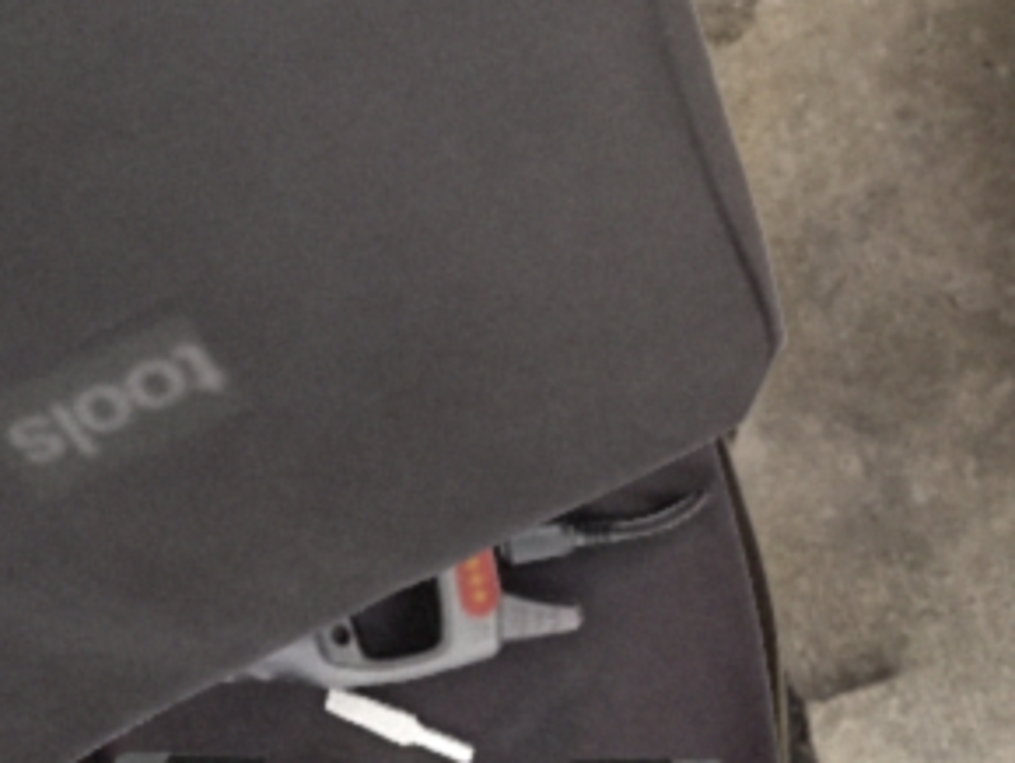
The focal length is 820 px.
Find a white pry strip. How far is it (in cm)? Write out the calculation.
Position in the image: (365, 715)
Edge pixels: (329, 700), (471, 753)
Apparent span = sqrt((471 - 329)^2 + (753 - 700)^2) = 152 px
Real span: about 5.1 cm
Distance from the camera = focal length * real span / apparent span = 820 * 5.1 / 152 = 27.5 cm
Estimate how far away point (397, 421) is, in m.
0.142
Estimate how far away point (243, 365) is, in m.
0.128
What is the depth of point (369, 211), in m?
0.128
